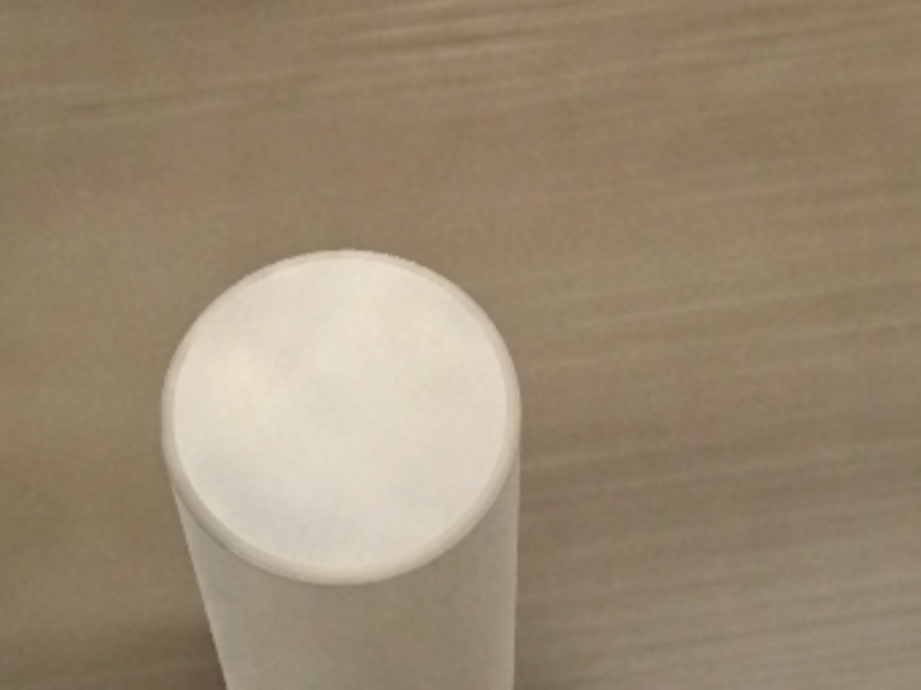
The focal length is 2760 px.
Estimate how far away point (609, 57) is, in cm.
34.1
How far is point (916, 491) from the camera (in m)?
0.32
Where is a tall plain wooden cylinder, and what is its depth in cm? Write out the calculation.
Pixel: (407, 416)
Endpoints: (166, 470), (519, 470)
Size in pixels = 519 - 166 = 353 px
Actual size ~ 2.8 cm
Distance = focal length * actual size / size in pixels = 2760 * 2.8 / 353 = 21.9 cm
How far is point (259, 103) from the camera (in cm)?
33.9
